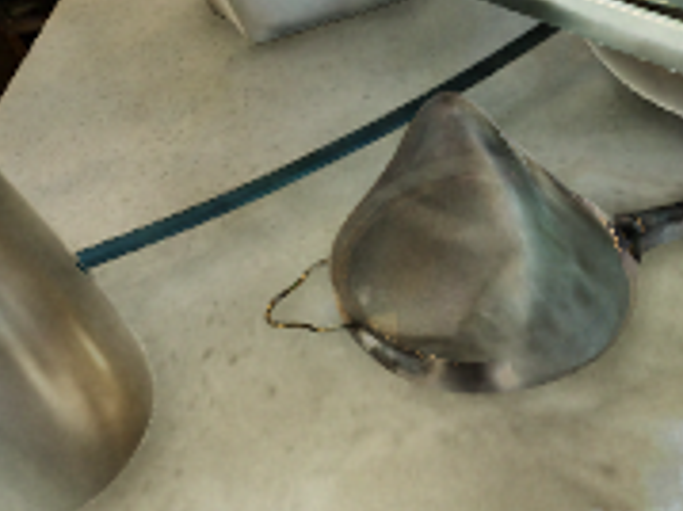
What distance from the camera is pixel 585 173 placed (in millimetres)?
256

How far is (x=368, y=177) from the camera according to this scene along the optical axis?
0.936ft

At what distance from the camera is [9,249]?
0.522ft

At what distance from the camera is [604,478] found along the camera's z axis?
6.75 inches

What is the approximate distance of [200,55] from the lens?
40.6 centimetres

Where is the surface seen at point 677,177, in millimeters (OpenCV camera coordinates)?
(130, -29, 244)

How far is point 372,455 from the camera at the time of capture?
192 mm

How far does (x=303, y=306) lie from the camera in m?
0.240

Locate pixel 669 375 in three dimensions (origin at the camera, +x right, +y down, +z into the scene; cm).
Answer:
(9.9, 3.7, 18.8)

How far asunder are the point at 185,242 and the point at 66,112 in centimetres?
16.8

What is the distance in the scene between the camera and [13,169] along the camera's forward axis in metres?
0.359
